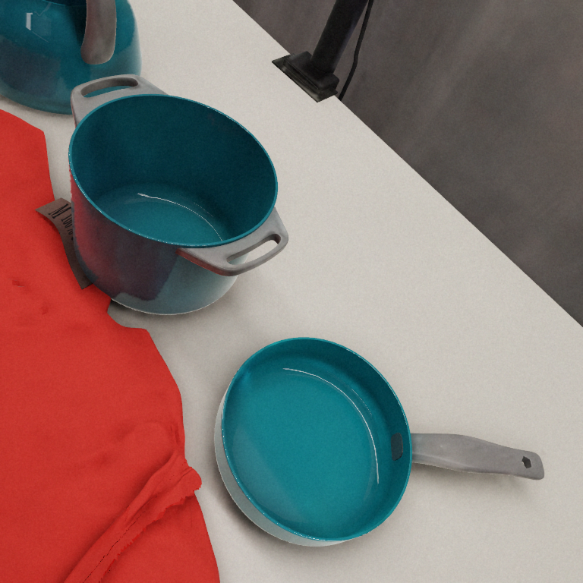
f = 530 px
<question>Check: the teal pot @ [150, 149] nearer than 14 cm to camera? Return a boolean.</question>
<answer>False</answer>
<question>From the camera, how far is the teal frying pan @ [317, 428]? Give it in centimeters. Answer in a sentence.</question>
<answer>It's about 32 cm away.</answer>
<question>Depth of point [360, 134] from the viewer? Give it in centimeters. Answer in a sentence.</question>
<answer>It's 51 cm away.</answer>
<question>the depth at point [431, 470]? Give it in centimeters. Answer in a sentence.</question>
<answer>It's roughly 34 cm from the lens.</answer>
